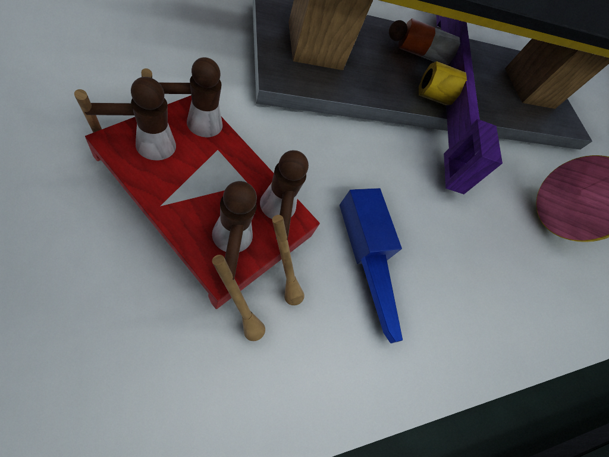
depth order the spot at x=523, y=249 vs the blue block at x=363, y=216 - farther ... spot at x=523, y=249
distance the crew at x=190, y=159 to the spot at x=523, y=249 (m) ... 0.153
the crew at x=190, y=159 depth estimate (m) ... 0.108
